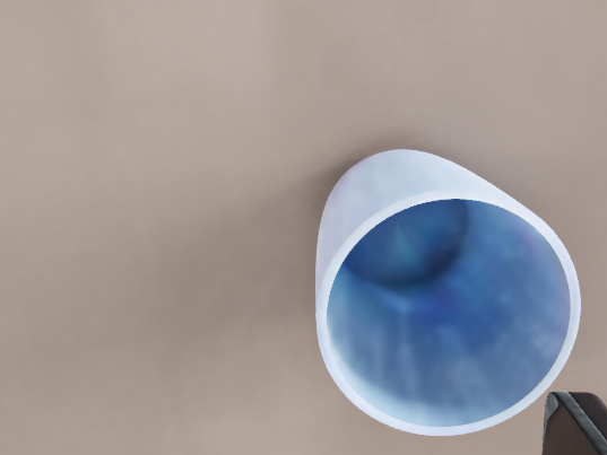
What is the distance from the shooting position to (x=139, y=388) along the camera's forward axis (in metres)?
0.446

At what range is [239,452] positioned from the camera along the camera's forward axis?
45.7cm

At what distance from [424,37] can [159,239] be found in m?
0.127

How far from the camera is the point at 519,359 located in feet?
1.170

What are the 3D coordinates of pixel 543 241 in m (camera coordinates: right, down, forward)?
(0.072, 0.004, 0.336)

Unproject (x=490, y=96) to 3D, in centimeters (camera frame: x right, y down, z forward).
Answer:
(7.0, -4.9, 42.1)

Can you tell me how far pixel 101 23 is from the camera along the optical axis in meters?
0.402

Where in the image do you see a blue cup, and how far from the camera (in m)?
[453, 312], 0.406 m

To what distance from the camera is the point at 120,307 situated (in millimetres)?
435

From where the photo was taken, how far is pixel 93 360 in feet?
1.447

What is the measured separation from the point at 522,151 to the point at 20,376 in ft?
0.715

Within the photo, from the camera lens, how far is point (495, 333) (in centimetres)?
37.8

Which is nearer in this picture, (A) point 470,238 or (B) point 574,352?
(A) point 470,238

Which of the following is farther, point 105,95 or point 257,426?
point 257,426

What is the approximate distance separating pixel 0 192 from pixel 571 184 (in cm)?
22.0

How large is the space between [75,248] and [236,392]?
0.290 ft

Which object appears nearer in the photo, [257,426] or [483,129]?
[483,129]

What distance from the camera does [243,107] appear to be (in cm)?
41.5
